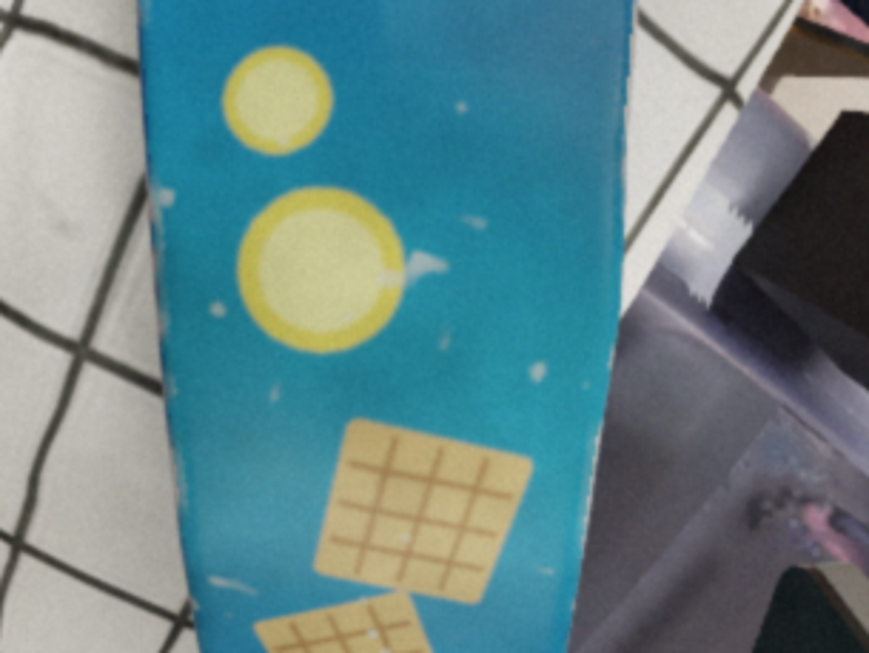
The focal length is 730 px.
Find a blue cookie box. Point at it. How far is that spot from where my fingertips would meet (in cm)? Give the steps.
Where the fingertips would meet: at (373, 613), depth ≈ 7.6 cm
Blue cookie box: at (437, 106), depth ≈ 6.2 cm
Ahead = object depth - fingertip depth = 6.2 - 7.6 = -1.4 cm
Right of the fingertips ≈ 0.6 cm
Down from the fingertips ≈ -4.9 cm
Distance = √(ahead² + right² + down²) = √((-1.4)² + 0.6² + (-4.9)²) = 5.1 cm
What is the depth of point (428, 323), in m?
0.070
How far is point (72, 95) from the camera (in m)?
0.101
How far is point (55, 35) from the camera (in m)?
0.097
